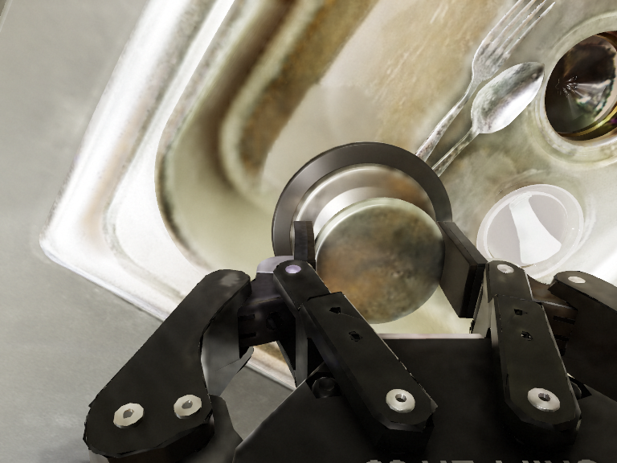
If I'm looking through this camera, how far away is the fork near (487, 50)?
Answer:
29.5 cm
If I'm looking through this camera, how far away is the surface at (426, 372)?
Answer:
8.7 cm
If I'm looking through this camera, how far away is the spoon near (485, 112)?
Answer:
31.3 cm
If I'm looking through this camera, how far away is the surface at (435, 144)?
Answer:
31.0 cm
